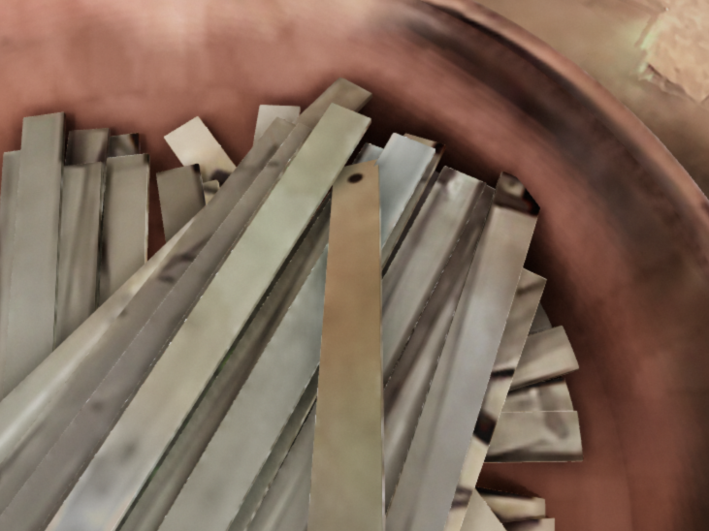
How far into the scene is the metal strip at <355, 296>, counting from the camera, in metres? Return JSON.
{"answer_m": 0.228}
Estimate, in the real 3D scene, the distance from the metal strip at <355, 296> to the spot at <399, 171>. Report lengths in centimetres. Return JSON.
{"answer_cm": 7.5}
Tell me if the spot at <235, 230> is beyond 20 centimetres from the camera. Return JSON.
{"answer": true}
